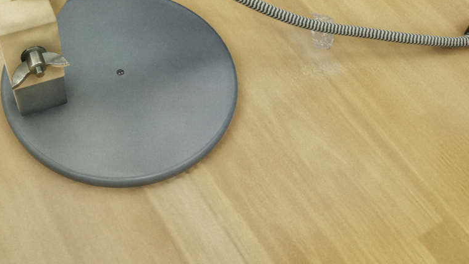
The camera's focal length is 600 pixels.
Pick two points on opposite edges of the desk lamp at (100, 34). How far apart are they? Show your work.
Real span ≈ 12.9 cm
Edges: (1, 77), (176, 2)
Apparent span = √((176 − 1)² + (77 − 2)²) = 190 px
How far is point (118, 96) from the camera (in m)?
0.365
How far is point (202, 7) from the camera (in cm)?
42.3
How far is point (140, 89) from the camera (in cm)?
36.9
